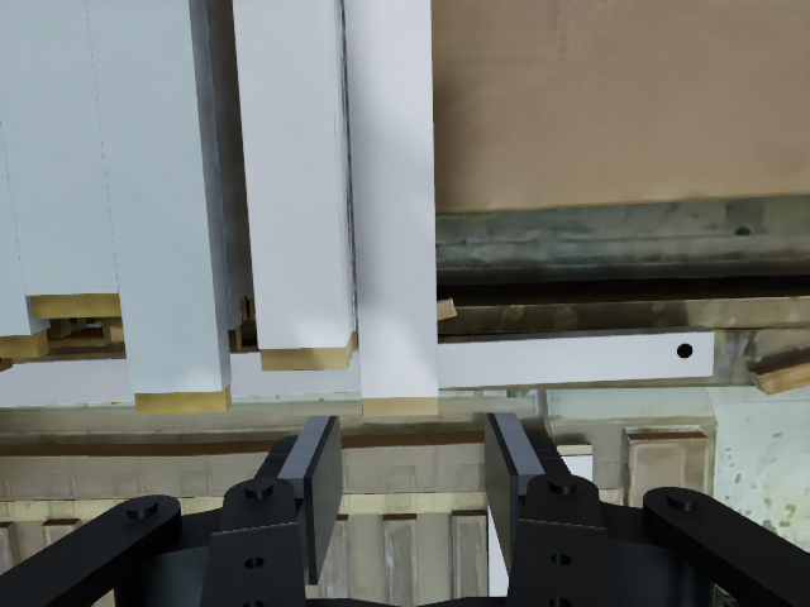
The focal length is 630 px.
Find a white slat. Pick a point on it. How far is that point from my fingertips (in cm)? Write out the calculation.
Where the fingertips would meet: at (412, 461), depth: about 15.0 cm
White slat: at (382, 48), depth: about 16.6 cm
Ahead = object depth - fingertip depth = 16.6 - 15.0 = 1.6 cm
Right of the fingertips: about -0.8 cm
Down from the fingertips: about -10.5 cm
Total distance = sqrt(ahead^2 + right^2 + down^2) = sqrt(1.6^2 + (-0.8)^2 + (-10.5)^2) = 10.7 cm
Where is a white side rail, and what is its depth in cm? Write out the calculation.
Pixel: (635, 345)
Edges: (575, 331), (577, 381)
Size in the image = sqrt((577 - 575)^2 + (381 - 331)^2) = 50 px
Real size: about 2.5 cm
Distance from the camera = focal length * real size / size in the image = 630 * 2.5 / 50 = 31.5 cm
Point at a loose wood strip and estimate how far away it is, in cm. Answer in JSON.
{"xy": [773, 378], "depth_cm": 32.8}
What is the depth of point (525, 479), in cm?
11.7
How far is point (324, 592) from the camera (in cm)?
42.9
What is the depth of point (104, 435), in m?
0.445
